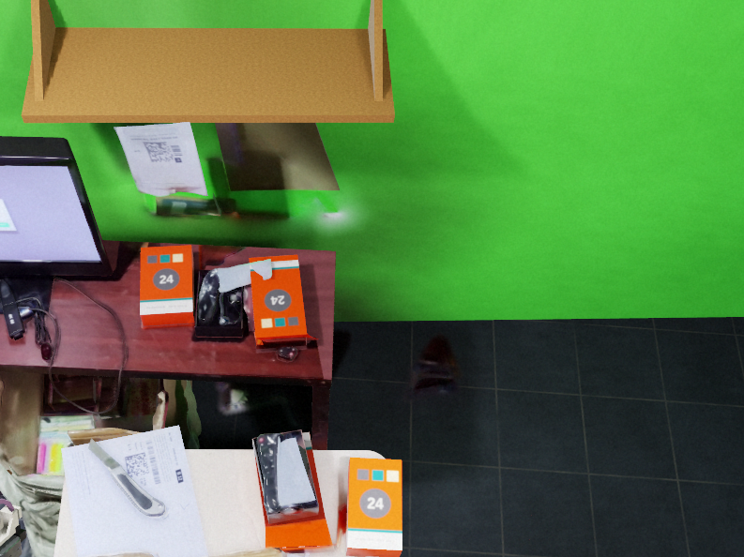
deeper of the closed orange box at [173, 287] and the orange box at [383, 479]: The closed orange box.
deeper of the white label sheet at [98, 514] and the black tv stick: The black tv stick.
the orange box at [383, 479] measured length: 0.17 m.
